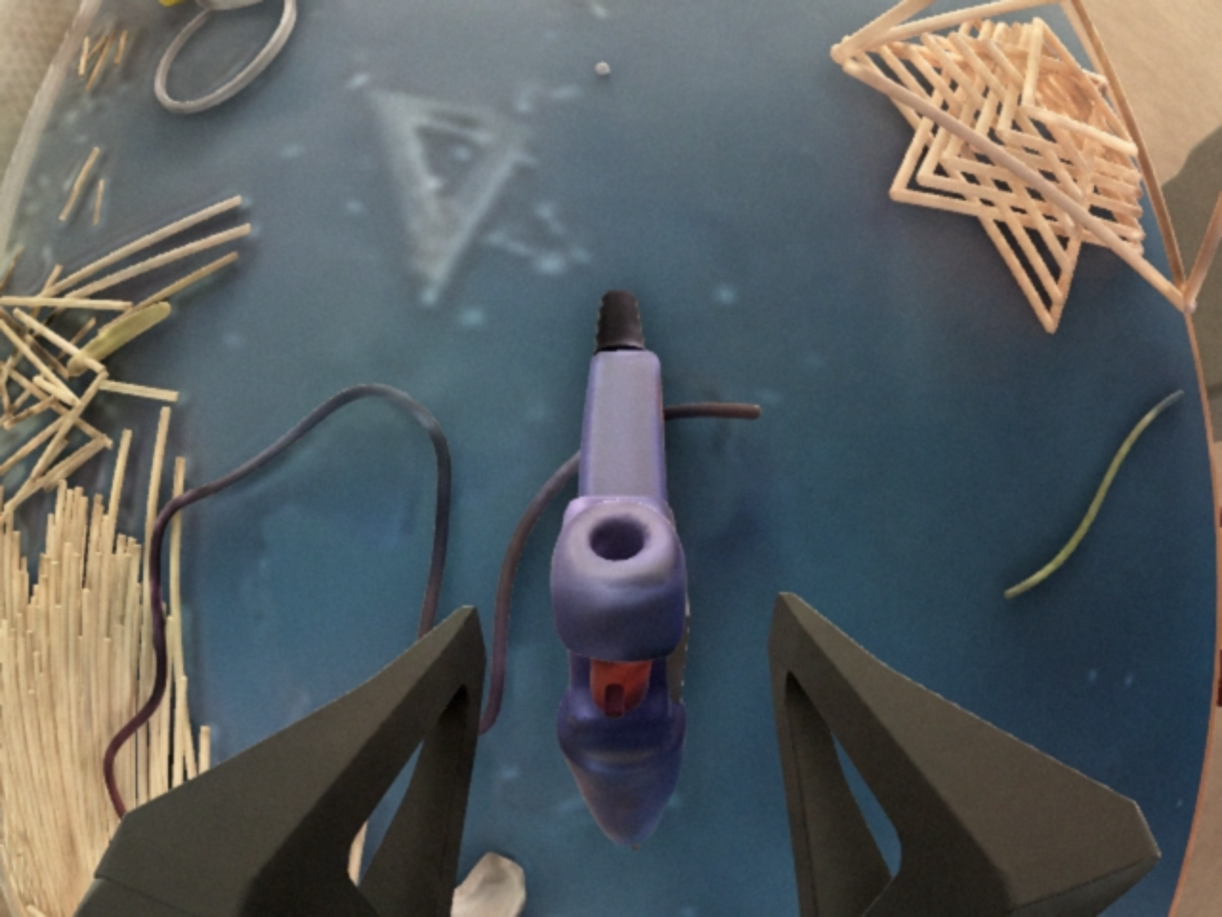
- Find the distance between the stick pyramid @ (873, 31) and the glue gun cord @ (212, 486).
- 264 millimetres
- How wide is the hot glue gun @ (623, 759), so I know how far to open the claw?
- 20 millimetres
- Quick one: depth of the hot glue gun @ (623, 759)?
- 111 millimetres
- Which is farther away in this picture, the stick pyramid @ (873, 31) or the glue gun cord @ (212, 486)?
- the glue gun cord
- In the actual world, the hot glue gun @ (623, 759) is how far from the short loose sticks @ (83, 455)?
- 242 millimetres
